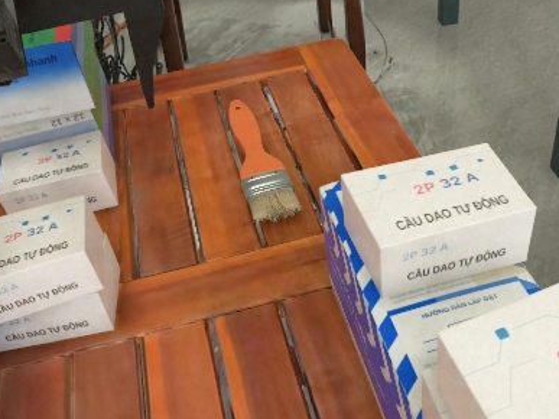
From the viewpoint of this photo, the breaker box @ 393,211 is 29.5 cm away.
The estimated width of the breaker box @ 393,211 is 8.3 cm.
